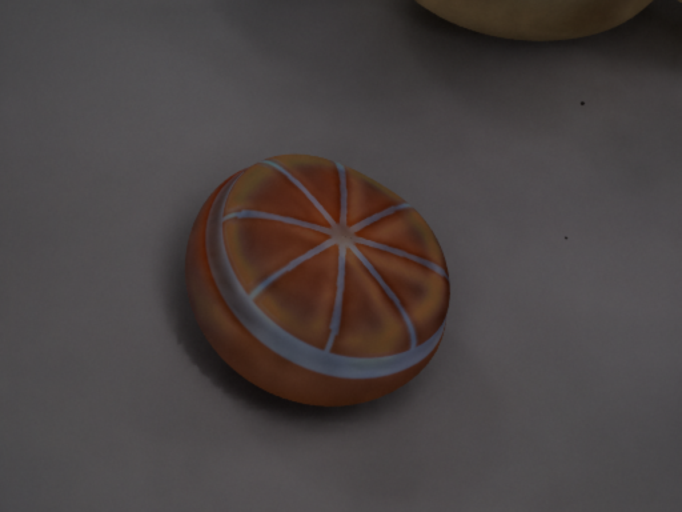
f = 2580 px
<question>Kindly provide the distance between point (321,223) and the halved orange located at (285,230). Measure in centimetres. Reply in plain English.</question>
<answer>Around 0.9 cm.</answer>
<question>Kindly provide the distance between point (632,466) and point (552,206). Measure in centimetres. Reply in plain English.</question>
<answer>Around 7.4 cm.</answer>
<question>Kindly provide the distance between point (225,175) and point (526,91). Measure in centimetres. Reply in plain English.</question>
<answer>Around 8.9 cm.</answer>
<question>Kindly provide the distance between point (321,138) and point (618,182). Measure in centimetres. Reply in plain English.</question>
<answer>Around 7.7 cm.</answer>
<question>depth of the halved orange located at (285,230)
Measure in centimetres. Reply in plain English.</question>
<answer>Roughly 56.0 cm from the viewpoint.</answer>
